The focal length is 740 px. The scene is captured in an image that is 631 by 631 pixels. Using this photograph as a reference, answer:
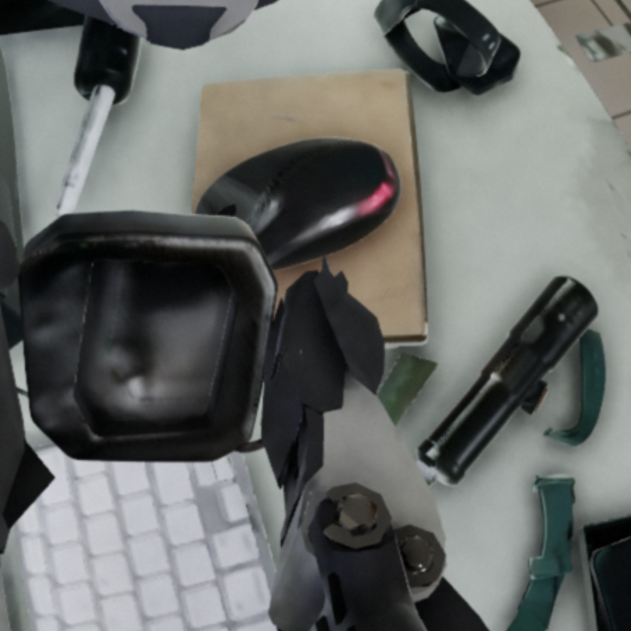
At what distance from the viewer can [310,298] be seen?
0.120 meters

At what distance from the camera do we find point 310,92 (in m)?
0.391

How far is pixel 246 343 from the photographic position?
4.87 inches

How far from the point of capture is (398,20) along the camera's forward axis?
14.03 inches

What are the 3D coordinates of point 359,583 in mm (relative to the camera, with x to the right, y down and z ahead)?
(6, 29, 78)

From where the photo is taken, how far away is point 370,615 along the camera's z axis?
0.236ft

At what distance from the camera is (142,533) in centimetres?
31.4

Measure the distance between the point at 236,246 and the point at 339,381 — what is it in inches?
1.07

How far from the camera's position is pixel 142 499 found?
320mm

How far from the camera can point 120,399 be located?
0.129 m

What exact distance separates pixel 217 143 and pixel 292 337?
0.293m

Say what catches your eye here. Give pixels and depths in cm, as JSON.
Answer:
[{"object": "green watch strap", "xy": [553, 562], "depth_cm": 29.4}, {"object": "black open casing", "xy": [135, 382], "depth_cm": 12.9}]

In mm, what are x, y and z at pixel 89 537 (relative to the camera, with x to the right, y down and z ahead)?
(-100, 102, 312)
